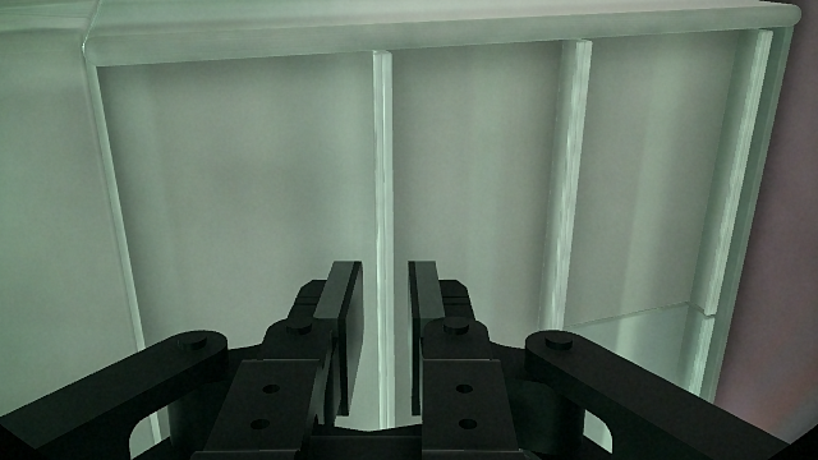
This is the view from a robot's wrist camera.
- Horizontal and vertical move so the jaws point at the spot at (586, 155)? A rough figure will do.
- You'd go 6 cm to the right and 3 cm up.
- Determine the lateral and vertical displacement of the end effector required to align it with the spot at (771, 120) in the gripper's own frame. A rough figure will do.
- 13 cm to the right and 3 cm up in the gripper frame.
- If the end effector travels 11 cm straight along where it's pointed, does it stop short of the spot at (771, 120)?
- no
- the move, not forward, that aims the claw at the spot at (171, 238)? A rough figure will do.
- Shift it 6 cm to the left and 1 cm up.
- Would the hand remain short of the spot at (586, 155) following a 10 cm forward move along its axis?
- no
